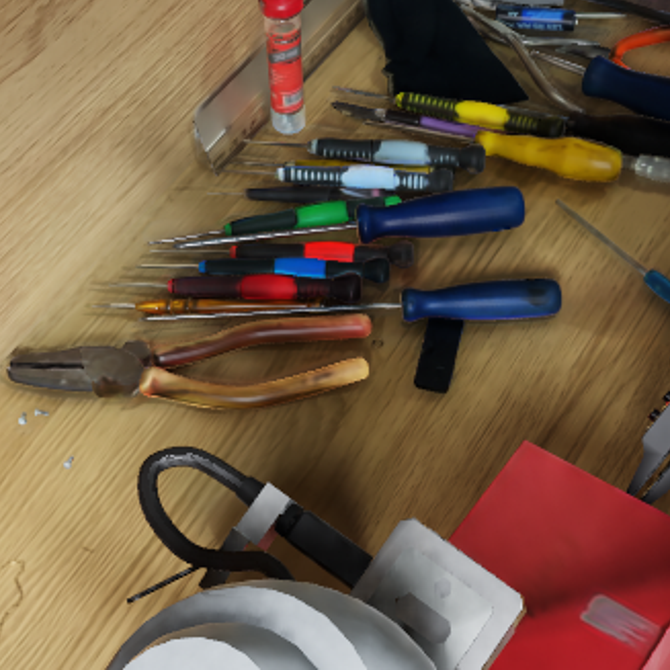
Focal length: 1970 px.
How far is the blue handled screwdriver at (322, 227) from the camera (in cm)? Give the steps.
True size ~ 18.6 cm
Opposite edges: (172, 245), (524, 205)
Apparent size = sqrt((524 - 172)**2 + (245 - 205)**2) = 354 px
Depth = focal length * true size / apparent size = 1970 * 18.6 / 354 = 103.5 cm
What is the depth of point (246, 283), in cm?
100.9
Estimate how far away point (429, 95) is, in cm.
112.8
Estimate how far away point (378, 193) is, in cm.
106.2
